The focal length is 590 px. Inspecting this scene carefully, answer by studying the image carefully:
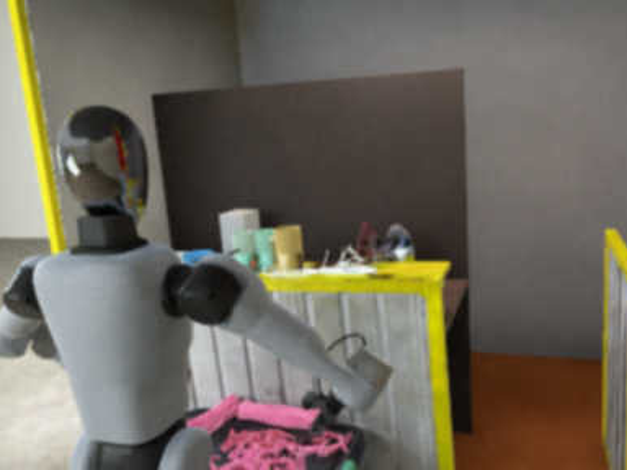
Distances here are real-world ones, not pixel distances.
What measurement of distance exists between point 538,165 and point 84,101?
2.073 metres

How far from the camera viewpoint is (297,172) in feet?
8.006

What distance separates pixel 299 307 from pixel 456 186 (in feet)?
2.612

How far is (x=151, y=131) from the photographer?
8.613ft

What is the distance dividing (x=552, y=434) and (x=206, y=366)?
1421mm

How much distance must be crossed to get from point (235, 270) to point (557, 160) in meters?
2.236

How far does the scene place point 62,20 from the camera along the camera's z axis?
2.168 meters

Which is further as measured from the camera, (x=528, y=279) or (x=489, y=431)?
(x=528, y=279)

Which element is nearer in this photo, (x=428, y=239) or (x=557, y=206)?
(x=428, y=239)

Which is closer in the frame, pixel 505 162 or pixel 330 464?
pixel 330 464

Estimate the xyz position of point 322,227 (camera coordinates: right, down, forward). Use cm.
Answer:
(3.8, -3.1, 245.4)

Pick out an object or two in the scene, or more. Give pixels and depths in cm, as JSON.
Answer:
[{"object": "tan cylindrical container", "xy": [291, 247], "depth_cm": 192.1}]

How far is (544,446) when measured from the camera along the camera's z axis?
227.6 centimetres

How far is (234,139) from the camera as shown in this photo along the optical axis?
2517 millimetres

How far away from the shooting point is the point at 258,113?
2448 millimetres

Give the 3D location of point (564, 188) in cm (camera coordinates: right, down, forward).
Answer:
(124.3, -23.1, 285.1)

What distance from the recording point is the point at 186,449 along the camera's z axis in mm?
1188

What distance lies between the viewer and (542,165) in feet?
9.402
